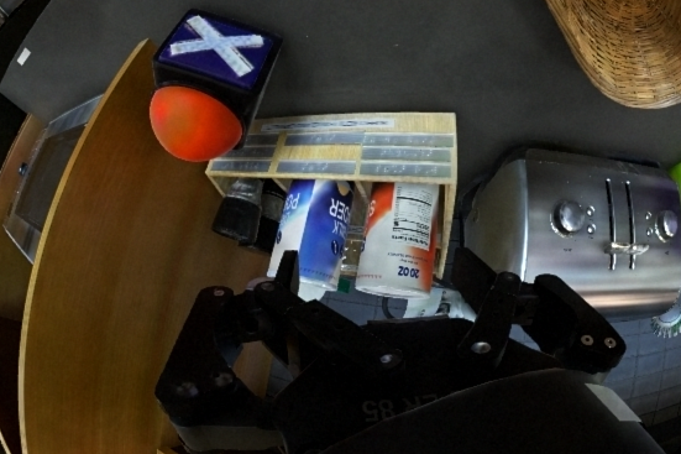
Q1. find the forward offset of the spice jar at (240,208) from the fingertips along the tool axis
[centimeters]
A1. 17.4

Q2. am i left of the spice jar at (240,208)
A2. nope

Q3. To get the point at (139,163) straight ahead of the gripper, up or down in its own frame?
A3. up

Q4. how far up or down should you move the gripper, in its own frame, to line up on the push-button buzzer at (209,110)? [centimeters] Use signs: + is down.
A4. -8.9

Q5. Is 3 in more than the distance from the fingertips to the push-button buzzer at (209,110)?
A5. nope

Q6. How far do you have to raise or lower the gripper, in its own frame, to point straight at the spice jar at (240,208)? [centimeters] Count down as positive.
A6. 1.7

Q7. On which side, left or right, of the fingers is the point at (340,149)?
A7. left

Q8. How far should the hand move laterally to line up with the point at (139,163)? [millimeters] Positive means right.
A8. -224

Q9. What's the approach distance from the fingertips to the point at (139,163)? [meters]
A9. 0.114

